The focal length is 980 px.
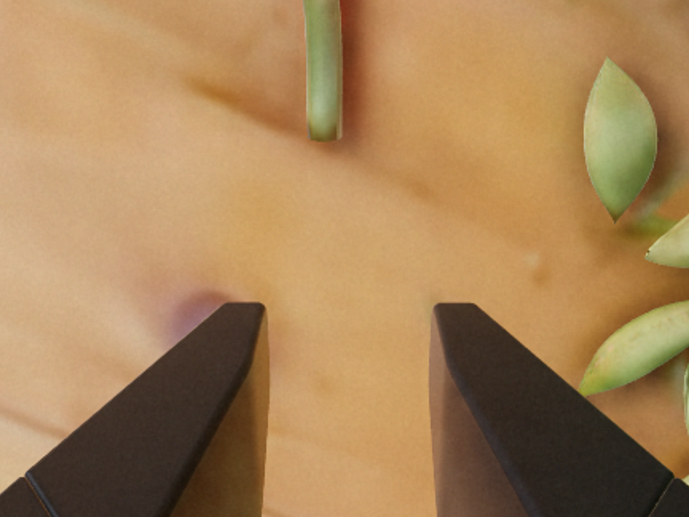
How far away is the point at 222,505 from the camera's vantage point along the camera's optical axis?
0.07 m

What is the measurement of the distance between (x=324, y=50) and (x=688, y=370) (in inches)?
3.24

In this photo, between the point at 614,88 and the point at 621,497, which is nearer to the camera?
the point at 621,497

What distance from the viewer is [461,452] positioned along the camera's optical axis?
0.08 m

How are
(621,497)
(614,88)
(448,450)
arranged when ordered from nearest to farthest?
1. (621,497)
2. (448,450)
3. (614,88)

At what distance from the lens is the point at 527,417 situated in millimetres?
71

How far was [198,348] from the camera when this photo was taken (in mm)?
83

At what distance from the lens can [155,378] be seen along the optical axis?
77 millimetres

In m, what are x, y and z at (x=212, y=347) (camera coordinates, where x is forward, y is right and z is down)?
(0.083, -0.011, 0.007)

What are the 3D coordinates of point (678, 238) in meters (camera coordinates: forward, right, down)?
(0.157, 0.053, -0.003)

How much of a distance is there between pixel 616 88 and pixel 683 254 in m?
0.03

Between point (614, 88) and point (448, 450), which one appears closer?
point (448, 450)

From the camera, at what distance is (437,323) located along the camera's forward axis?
0.293 feet

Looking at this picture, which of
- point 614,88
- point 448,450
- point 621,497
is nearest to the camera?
point 621,497

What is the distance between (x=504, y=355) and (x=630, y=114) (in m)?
0.08

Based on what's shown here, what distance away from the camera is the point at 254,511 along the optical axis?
86 millimetres

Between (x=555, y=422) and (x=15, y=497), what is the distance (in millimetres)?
37

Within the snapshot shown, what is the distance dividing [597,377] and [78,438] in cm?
11.6

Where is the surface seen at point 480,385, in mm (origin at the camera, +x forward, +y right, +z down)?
(76, 11, 10)

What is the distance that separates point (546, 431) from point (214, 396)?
25 mm

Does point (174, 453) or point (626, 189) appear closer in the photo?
point (174, 453)

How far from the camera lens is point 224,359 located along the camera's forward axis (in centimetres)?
8.1

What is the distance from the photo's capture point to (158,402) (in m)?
0.07
